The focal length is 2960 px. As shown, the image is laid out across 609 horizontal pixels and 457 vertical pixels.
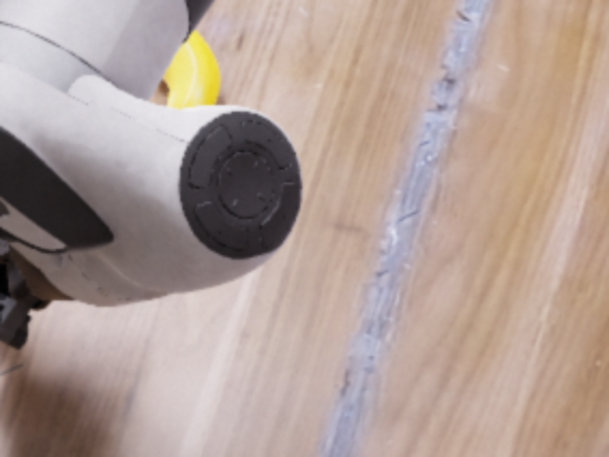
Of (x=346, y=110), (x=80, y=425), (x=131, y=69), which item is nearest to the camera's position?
(x=131, y=69)

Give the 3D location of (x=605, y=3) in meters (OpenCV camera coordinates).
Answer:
(0.194, -0.145, 1.903)

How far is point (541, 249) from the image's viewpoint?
1.762 metres

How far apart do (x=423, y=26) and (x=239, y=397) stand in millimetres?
323

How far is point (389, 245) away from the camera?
5.775 feet

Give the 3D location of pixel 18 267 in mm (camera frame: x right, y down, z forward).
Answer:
(-151, 20, 1558)

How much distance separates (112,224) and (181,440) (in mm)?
290

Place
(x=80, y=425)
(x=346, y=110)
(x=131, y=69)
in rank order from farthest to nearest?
(x=346, y=110), (x=80, y=425), (x=131, y=69)

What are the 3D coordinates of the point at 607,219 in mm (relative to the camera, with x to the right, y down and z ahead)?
(182, -5, 1779)

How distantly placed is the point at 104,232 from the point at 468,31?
0.539m

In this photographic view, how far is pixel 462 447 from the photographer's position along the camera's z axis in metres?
1.662

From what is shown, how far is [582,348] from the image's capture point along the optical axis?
5.617ft

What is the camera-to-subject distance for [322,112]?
1.831 metres

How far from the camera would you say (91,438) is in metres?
1.658

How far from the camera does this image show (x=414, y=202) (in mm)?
1784

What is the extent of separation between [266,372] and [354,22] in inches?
11.47

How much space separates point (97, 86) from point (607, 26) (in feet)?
1.939

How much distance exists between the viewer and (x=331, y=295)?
1733mm

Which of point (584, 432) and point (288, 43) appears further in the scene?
point (288, 43)

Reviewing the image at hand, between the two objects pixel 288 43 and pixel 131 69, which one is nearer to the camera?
pixel 131 69

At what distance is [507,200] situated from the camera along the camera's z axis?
1787mm

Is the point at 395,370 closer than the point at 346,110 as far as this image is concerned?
Yes

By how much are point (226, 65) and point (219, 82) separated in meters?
0.041
